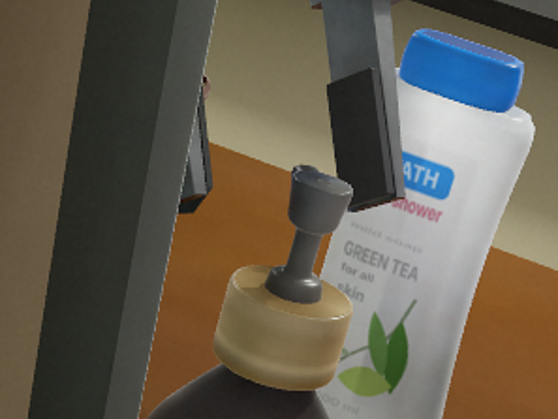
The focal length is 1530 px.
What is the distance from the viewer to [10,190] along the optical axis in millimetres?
364

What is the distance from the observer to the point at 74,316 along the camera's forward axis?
14.57 inches

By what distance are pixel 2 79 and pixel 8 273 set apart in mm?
50

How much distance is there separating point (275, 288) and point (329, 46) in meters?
0.093

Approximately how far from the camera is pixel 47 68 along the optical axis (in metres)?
0.348

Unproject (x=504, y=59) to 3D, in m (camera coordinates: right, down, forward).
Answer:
(0.102, -0.068, 0.692)

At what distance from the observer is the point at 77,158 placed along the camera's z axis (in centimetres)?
35.3

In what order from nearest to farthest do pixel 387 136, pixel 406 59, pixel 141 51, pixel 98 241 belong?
pixel 141 51 → pixel 98 241 → pixel 387 136 → pixel 406 59

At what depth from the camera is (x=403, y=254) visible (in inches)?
27.98

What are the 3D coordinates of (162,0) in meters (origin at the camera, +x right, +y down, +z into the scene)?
(-0.025, -0.045, 0.330)

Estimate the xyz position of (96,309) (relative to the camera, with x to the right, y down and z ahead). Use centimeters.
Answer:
(-4.3, 2.4, 36.7)

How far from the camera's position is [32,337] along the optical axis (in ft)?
1.240

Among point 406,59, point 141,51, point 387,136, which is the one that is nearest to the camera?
point 141,51

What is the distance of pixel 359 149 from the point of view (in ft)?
1.581

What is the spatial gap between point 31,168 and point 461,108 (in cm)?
36.0

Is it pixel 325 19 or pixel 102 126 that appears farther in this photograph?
pixel 325 19

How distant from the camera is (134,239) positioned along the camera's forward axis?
0.356 meters

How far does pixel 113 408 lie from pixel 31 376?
0.022m

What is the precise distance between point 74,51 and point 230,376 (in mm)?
144

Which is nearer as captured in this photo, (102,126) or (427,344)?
(102,126)

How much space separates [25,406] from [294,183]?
0.103m

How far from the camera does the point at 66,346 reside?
374 millimetres
